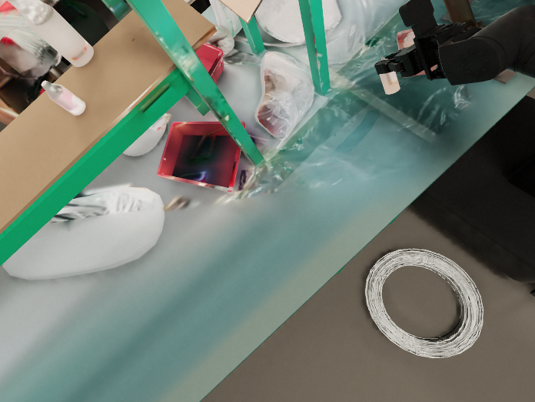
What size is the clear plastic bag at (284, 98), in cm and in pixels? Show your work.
True size ≈ 30.3 cm
Edge pixels: (279, 139), (290, 56)
Size in pixels = √((290 − 279)² + (139 − 56)²) = 84 px
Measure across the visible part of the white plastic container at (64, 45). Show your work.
True size ≈ 6.5 cm
Edge pixels: (39, 35), (59, 13)
Size in pixels = √((59 − 39)² + (35 − 13)²) = 30 px
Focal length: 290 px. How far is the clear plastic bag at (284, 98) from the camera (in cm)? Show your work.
Depth = focal length × true size / size in pixels = 290 × 30.3 / 84 = 104.6 cm
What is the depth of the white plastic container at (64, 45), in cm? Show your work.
Depth = focal length × true size / size in pixels = 290 × 6.5 / 30 = 62.8 cm
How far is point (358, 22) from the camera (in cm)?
110.1
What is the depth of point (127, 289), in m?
1.03
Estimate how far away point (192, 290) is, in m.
0.94
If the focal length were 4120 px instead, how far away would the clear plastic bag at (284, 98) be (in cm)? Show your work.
Depth = focal length × true size / size in pixels = 4120 × 30.3 / 84 = 1486.1 cm
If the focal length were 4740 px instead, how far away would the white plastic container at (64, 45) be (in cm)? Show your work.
Depth = focal length × true size / size in pixels = 4740 × 6.5 / 30 = 1027.0 cm
